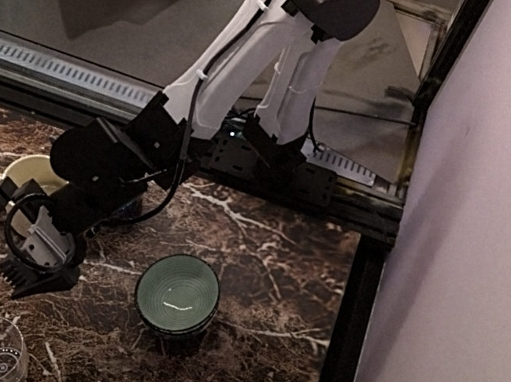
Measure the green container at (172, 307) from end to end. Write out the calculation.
True size ~ 11.2 cm
Edge pixels: (148, 322), (208, 263)
Apparent size = sqrt((208 - 148)**2 + (322 - 263)**2) = 84 px
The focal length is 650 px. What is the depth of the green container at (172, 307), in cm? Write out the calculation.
Depth = focal length * true size / apparent size = 650 * 11.2 / 84 = 86.7 cm
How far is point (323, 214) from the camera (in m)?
1.055
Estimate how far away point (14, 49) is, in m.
1.094
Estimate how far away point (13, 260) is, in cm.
64.2
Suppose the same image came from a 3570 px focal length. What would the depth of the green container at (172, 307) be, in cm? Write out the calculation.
Depth = focal length * true size / apparent size = 3570 * 11.2 / 84 = 476.0 cm
